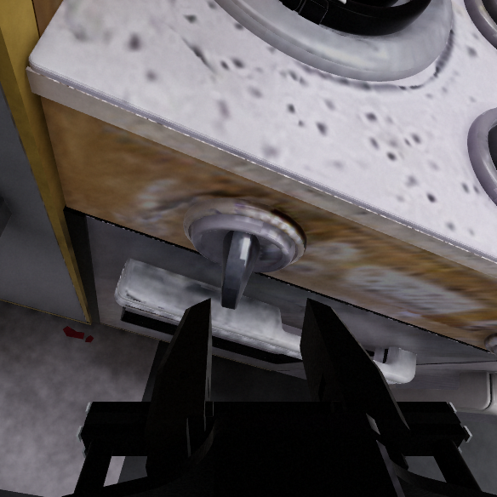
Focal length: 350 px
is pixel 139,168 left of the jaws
yes

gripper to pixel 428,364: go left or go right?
right

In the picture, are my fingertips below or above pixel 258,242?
below

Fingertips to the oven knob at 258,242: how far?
approximately 33 millimetres

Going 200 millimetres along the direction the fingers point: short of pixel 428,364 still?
no

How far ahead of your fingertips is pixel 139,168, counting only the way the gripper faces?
approximately 26 millimetres

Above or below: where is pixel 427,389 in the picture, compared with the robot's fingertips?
below

